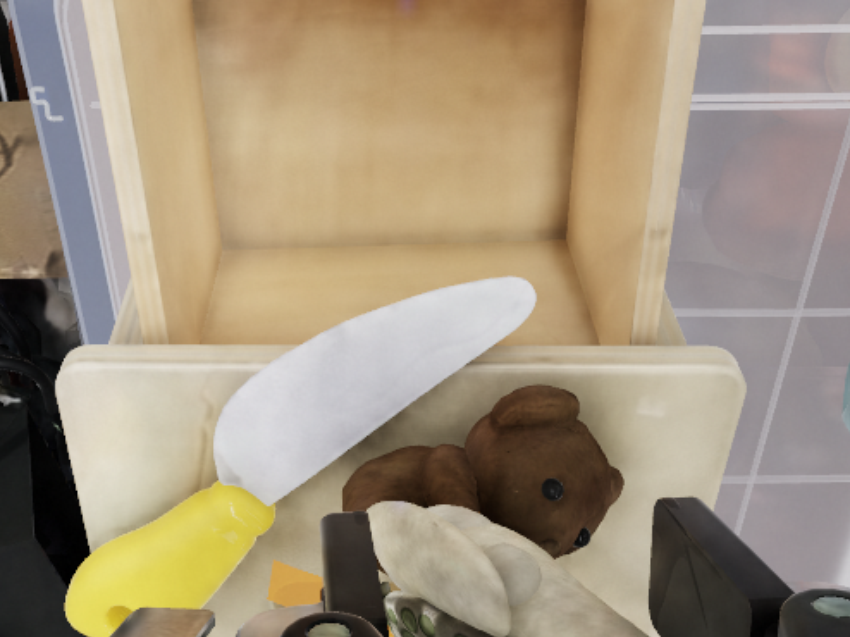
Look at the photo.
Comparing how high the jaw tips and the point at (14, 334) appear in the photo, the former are lower.
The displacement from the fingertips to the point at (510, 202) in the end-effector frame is 2.8 cm right, 4.0 cm up and 15.2 cm forward.
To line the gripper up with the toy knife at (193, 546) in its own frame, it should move 5.7 cm left and 2.7 cm down.
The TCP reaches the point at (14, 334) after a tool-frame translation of 16.6 cm left, 4.1 cm down and 34.4 cm forward.
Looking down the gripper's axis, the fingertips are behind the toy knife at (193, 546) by 6.5 cm.
